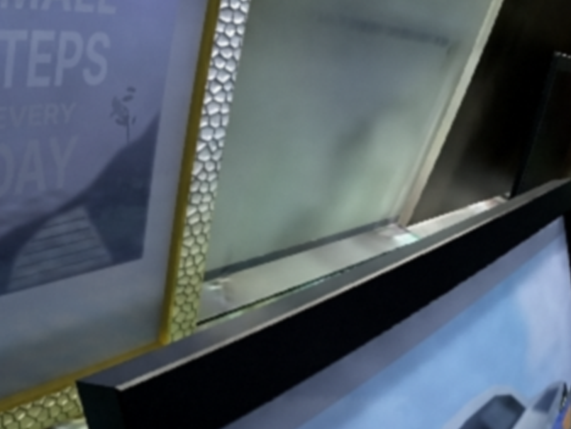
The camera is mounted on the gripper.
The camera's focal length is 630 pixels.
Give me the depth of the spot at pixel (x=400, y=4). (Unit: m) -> 0.501 metres
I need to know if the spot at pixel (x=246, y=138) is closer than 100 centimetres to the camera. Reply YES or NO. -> YES
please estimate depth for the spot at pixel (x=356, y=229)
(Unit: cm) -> 66.2 centimetres
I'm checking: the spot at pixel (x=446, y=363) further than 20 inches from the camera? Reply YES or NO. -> NO
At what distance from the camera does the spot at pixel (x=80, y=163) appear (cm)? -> 28.8 centimetres
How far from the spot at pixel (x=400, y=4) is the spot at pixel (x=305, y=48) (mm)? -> 117 millimetres
